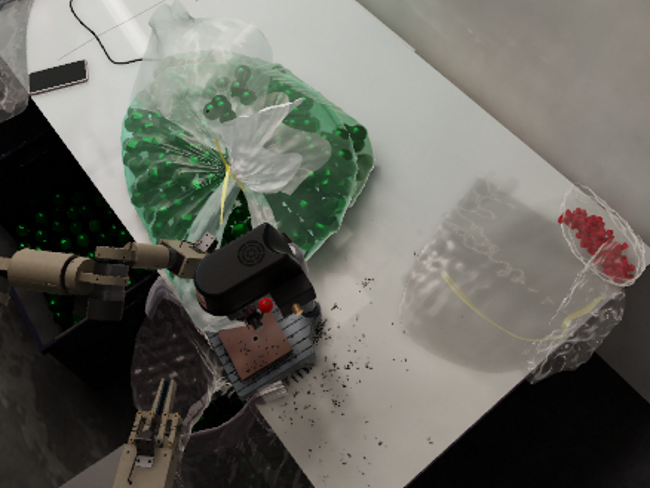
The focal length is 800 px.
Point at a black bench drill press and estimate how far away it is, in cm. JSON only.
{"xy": [255, 275], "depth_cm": 129.7}
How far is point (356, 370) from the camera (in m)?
1.53
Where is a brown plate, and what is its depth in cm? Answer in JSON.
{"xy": [269, 349], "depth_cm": 154.5}
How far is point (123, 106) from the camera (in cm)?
197.9
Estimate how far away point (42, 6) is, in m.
2.22
